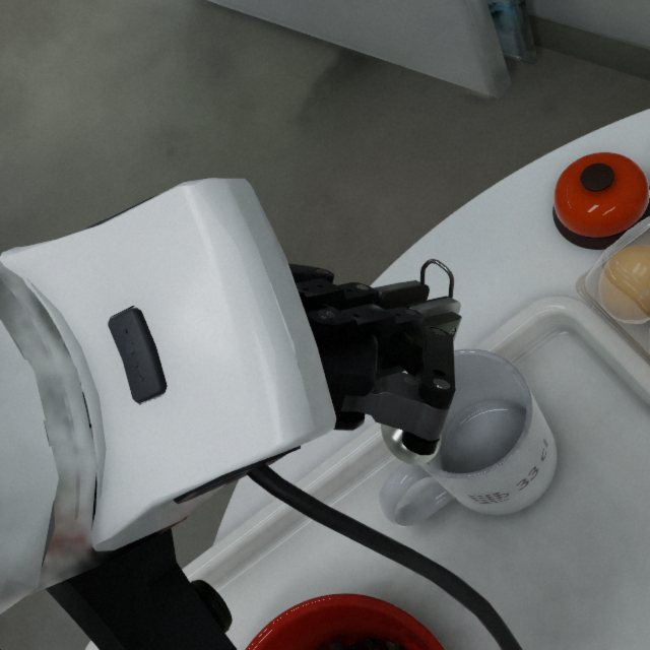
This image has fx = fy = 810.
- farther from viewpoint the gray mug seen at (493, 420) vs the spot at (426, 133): The spot at (426, 133)
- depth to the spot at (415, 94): 1.7 metres
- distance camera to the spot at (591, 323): 0.5 metres
